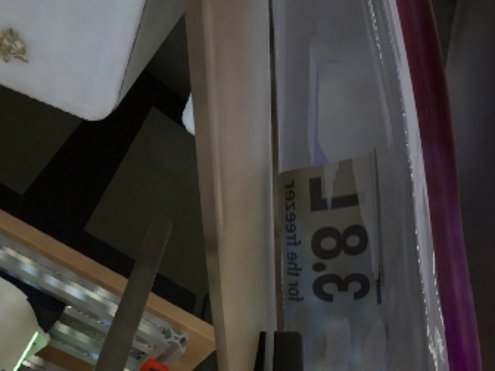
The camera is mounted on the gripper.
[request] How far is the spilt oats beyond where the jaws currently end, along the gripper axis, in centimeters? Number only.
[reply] 34.6
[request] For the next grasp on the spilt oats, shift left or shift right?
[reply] left
